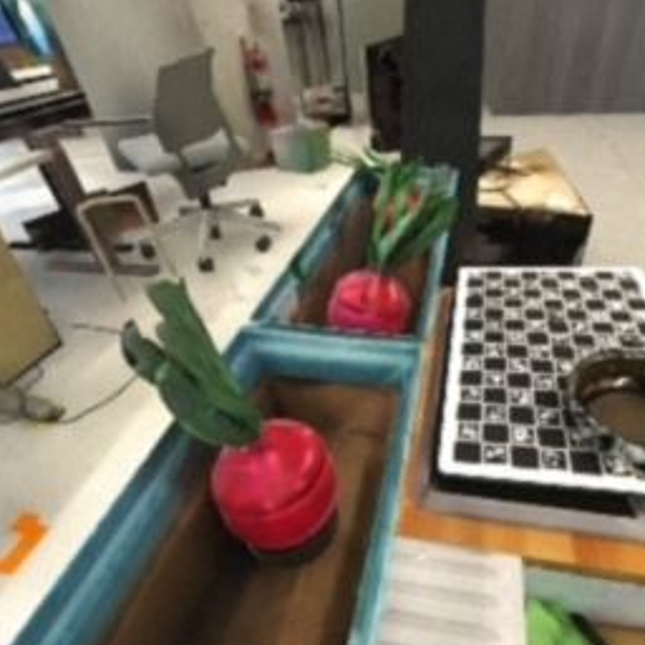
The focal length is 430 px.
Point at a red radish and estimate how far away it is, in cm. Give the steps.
Position in the image: (253, 495)
Opposite edges: (150, 280), (307, 536)
Size in pixels = sqrt((307 - 150)^2 + (536 - 280)^2) = 300 px
Actual size ≈ 11.1 cm
Depth = focal length * actual size / size in pixels = 430 * 11.1 / 300 = 15.9 cm
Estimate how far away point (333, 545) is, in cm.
19.7
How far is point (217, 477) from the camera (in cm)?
16.8
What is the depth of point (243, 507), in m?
0.16
